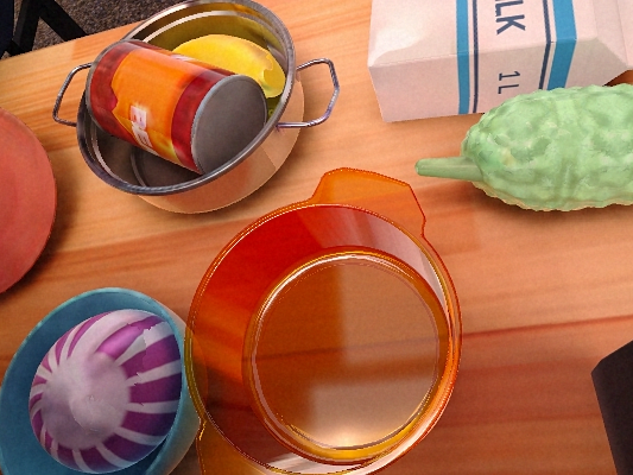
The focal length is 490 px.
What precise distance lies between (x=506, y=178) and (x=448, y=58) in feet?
0.159

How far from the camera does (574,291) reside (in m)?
0.162

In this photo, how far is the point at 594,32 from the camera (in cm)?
15.4

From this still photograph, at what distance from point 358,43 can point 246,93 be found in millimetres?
66

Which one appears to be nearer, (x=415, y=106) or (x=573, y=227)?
(x=573, y=227)

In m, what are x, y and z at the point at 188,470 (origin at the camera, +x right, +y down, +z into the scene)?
(-0.046, 0.083, 0.177)

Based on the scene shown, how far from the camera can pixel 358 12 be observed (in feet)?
0.773

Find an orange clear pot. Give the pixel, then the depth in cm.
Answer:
(280, 379), 17.7 cm

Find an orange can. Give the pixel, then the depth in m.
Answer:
[216, 100], 0.183 m

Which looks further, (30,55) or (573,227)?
(30,55)

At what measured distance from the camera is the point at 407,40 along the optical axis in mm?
174

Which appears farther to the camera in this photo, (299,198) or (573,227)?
(299,198)

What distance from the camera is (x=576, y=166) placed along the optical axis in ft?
0.468

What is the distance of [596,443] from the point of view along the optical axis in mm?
145

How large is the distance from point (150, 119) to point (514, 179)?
0.134 m

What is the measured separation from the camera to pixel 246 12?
215mm

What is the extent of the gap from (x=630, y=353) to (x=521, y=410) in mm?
58

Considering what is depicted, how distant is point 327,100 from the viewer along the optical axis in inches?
8.71

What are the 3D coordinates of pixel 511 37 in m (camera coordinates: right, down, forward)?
(0.065, -0.067, 0.163)
